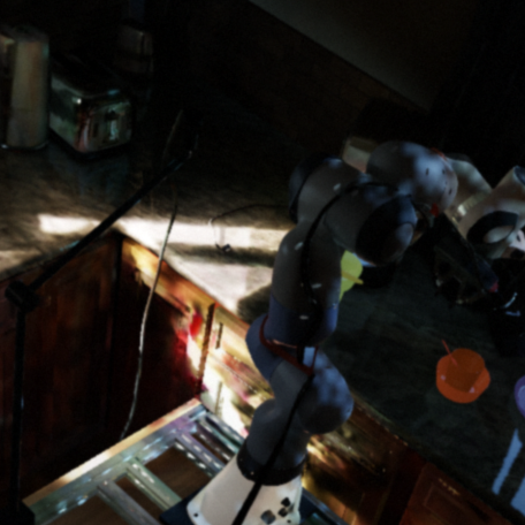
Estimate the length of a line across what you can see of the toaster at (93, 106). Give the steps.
True span ≈ 25.3 cm
Opposite edges: (93, 56), (93, 157)
Span in pixels = 157 − 56 = 101 px
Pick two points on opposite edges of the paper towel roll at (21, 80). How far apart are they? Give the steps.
True span ≈ 29.8 cm
Opposite edges: (21, 17), (21, 147)
Span in pixels = 147 − 17 = 130 px
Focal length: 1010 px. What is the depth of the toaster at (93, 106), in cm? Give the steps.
Depth = focal length × true span ÷ span in pixels = 1010 × 25.3 ÷ 101 = 253.0 cm
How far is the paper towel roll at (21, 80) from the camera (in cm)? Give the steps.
Depth = focal length × true span ÷ span in pixels = 1010 × 29.8 ÷ 130 = 231.5 cm
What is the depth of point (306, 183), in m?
1.526
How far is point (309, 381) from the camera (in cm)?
163.5
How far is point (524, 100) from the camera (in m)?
2.232
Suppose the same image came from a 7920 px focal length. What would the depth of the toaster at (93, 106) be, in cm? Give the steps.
Depth = focal length × true span ÷ span in pixels = 7920 × 25.3 ÷ 101 = 1983.9 cm
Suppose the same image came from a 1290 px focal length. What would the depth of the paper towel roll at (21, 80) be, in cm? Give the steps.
Depth = focal length × true span ÷ span in pixels = 1290 × 29.8 ÷ 130 = 295.7 cm
